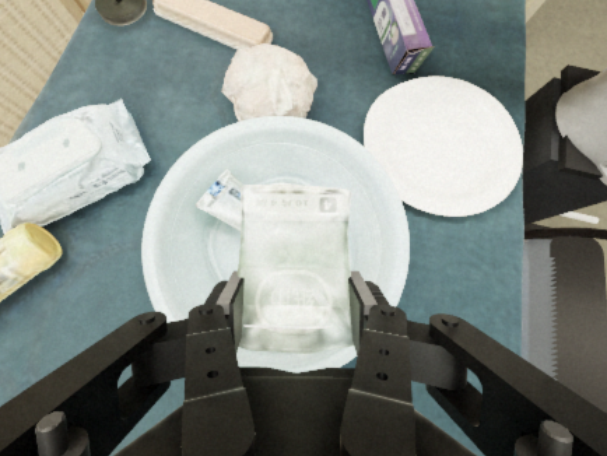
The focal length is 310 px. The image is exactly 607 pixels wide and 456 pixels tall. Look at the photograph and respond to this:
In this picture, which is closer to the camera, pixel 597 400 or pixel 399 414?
pixel 399 414

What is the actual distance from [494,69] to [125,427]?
0.587 metres

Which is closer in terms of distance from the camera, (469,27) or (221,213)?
(221,213)

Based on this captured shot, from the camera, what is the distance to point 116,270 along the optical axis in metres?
0.381

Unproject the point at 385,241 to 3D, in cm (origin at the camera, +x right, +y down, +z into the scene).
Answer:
(8.2, 1.0, 32.6)

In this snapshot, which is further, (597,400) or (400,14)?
(597,400)

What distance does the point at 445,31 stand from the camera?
0.475 m

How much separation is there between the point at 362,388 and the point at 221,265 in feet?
1.094

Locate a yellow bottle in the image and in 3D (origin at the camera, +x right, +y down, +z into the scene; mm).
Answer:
[28, 248], at (-307, 20, 327)

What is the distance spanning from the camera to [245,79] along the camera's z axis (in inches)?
14.11

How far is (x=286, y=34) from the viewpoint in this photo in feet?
1.517

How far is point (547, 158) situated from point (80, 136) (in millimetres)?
613

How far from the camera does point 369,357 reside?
8.0 centimetres

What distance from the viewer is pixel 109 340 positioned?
91 mm

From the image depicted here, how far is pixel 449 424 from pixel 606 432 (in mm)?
358

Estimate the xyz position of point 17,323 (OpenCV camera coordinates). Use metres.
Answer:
(-0.346, 0.112, 0.363)

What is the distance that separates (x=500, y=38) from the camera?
476 mm

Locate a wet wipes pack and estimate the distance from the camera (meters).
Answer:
[77,160], 0.334 meters

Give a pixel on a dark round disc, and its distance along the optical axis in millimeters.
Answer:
(120, 9), 442 millimeters

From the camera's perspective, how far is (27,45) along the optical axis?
730 mm

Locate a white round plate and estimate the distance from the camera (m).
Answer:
(423,122), 0.437 m

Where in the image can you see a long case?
(206, 18)
